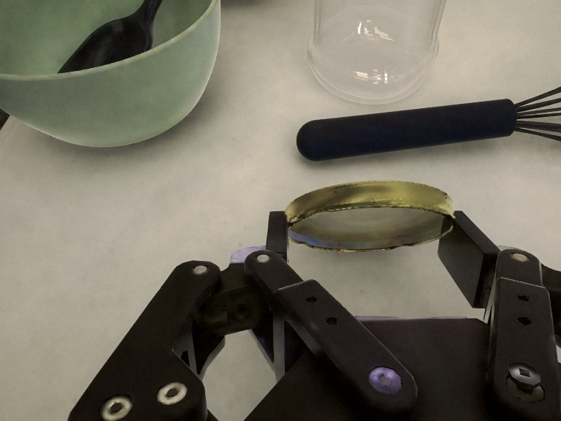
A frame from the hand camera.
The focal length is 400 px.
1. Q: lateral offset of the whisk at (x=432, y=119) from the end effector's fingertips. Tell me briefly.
Estimate: 4.8cm right.
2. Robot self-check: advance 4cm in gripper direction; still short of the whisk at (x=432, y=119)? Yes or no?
yes
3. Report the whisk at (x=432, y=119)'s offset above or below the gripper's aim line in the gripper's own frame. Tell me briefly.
A correction of 3.3cm up.
